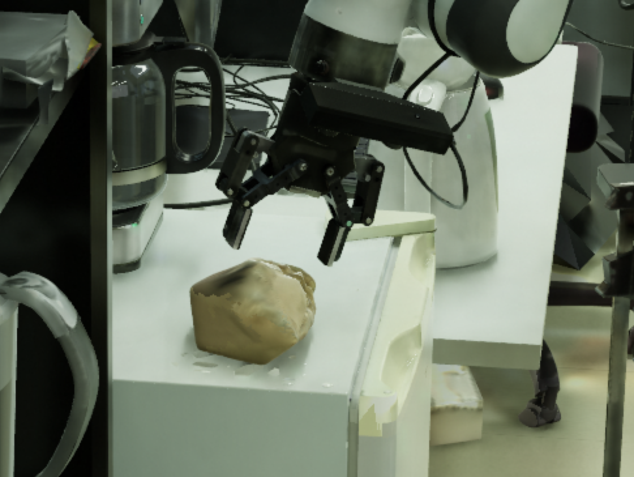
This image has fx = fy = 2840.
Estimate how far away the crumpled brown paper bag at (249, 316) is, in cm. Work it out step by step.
Actual size ≈ 11.6 cm
Edges: (193, 320), (315, 312)
Size in pixels = √((315 − 193)² + (320 − 312)²) = 122 px
Depth = focal length × actual size ÷ size in pixels = 2840 × 11.6 ÷ 122 = 270.0 cm
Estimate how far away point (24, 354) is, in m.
2.47
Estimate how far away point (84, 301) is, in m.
2.45
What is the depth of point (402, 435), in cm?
254.1
